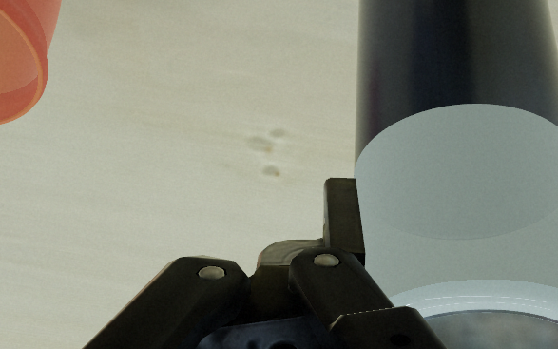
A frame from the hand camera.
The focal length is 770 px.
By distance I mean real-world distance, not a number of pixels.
Pixel <264, 253> and pixel <316, 11> are 22.3 cm apart.
Pixel <2, 287> appears at a camera distance of 56.9 cm.
Pixel <180, 313> appears at a camera distance of 10.9 cm.
From the lens, pixel <128, 305> is about 11.0 cm away.
The distance separating pixel <2, 287> and pixel <180, 313> is roughly 50.2 cm.
The distance from the camera to pixel <144, 28> comes out to 36.0 cm.
